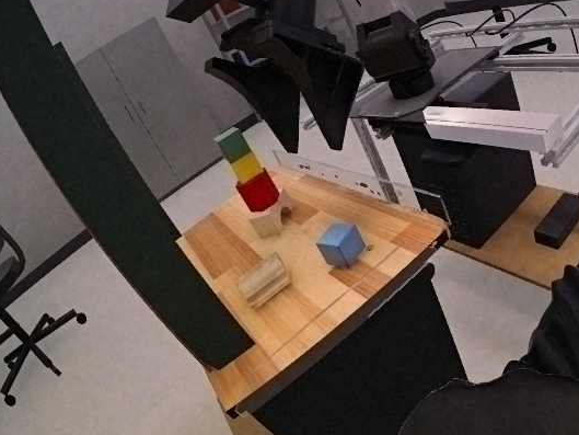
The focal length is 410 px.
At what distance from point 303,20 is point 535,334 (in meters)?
0.30

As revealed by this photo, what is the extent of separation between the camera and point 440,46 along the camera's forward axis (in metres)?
0.87

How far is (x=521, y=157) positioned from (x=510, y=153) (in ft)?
0.16

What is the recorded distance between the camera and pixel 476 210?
0.76m

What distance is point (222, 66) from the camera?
1.136 feet

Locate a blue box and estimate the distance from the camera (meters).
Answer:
(338, 240), 0.359 meters

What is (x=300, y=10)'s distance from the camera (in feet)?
1.04

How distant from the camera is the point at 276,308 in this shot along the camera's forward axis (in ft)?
1.22

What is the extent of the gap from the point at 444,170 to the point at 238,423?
0.78m

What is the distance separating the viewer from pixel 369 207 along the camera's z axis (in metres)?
0.44

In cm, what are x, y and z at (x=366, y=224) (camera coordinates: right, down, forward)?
(7.9, 0.7, 41.3)

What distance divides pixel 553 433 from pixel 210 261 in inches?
17.04

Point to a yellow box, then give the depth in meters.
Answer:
[241,170], 0.463 meters

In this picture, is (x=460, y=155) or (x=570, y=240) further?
(x=570, y=240)

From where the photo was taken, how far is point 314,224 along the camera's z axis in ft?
1.52

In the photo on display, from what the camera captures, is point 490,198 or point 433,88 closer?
point 433,88

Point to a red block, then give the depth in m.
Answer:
[257, 198], 0.476 m

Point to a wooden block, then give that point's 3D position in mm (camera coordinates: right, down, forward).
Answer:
(257,282), at (-30, 61, 381)

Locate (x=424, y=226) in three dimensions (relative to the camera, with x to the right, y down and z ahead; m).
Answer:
(0.124, 0.009, 0.362)

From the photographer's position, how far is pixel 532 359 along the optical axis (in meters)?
0.21

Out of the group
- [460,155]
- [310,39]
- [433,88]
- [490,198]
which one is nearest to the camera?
[310,39]
